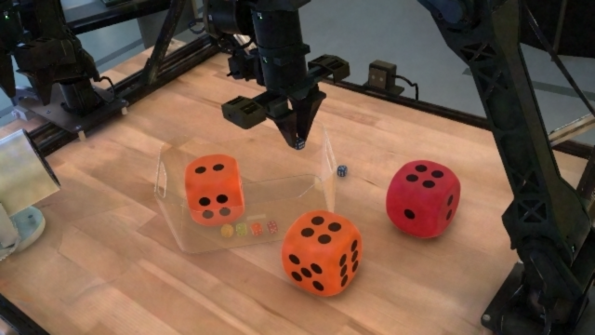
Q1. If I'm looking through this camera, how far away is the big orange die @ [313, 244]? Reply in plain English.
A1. Roughly 0.712 m from the viewpoint.

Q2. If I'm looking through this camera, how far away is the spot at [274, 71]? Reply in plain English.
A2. Roughly 0.714 m from the viewpoint.

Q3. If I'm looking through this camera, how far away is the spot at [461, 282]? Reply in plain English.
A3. Roughly 0.746 m from the viewpoint.

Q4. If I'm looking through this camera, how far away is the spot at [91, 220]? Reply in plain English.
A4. Roughly 0.916 m from the viewpoint.

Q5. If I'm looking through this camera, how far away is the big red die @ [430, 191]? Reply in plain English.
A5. Roughly 0.770 m from the viewpoint.

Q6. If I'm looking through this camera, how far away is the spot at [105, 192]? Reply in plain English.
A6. Roughly 0.971 m from the viewpoint.

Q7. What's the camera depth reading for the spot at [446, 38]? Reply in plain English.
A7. Depth: 0.532 m.

